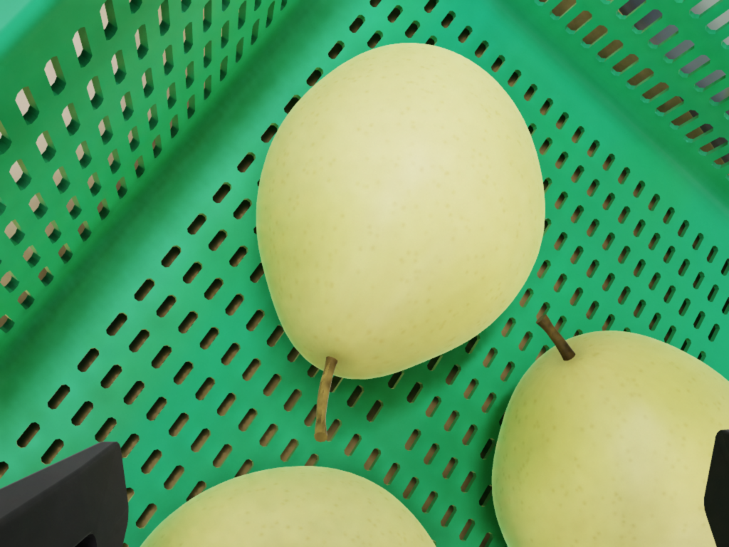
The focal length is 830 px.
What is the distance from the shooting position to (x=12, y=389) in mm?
213

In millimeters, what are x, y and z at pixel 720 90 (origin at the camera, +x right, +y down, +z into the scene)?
(113, -58, 266)

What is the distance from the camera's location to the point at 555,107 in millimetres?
282

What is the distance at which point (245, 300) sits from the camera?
0.776 feet

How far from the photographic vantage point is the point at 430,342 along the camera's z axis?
0.191 metres

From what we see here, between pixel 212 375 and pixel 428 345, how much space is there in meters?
0.070

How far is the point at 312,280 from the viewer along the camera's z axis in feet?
0.601

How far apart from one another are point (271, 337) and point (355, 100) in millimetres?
84

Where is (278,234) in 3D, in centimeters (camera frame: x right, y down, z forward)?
(-2.0, -0.9, 19.1)

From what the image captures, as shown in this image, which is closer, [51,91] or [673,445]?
[51,91]

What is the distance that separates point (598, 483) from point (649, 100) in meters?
0.147

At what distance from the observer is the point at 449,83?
0.633 ft

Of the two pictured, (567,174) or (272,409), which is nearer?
(272,409)

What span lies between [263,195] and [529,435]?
8.8cm

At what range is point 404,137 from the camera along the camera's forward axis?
7.13 inches

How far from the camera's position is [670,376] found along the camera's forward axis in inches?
7.95

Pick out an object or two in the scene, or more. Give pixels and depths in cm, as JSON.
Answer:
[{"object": "yellow pear", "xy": [413, 230], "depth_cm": 17.8}]
